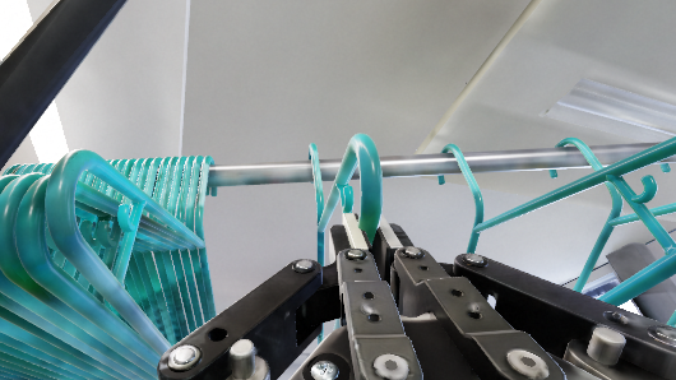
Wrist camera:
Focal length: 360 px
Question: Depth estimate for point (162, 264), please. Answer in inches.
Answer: approximately 13.4 in

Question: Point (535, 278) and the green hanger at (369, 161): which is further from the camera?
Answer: the green hanger at (369, 161)

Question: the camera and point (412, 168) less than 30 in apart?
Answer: yes

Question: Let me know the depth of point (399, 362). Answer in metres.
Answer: approximately 0.067 m

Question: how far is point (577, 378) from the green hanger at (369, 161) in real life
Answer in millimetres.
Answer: approximately 87 mm

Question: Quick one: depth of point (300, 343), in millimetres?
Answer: approximately 110 mm

